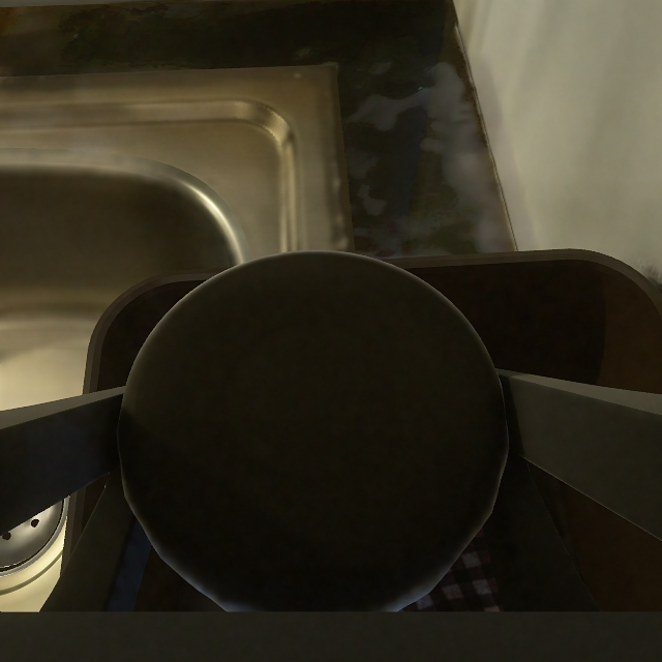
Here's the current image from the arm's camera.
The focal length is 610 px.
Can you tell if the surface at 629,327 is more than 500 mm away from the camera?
No
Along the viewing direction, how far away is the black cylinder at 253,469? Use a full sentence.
Measured from the camera, the black cylinder at 253,469 is 73 mm away.
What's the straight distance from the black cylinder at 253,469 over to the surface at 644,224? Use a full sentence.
Between the black cylinder at 253,469 and the surface at 644,224, the distance is 191 mm.
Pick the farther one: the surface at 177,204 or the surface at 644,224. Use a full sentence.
For the surface at 177,204 versus the surface at 644,224, the deeper object is the surface at 177,204.
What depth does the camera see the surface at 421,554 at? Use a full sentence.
The camera is separated from the surface at 421,554 by 68 mm.
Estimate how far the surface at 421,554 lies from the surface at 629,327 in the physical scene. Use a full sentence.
distance from the surface at 629,327 to the surface at 421,554 is roughly 175 mm
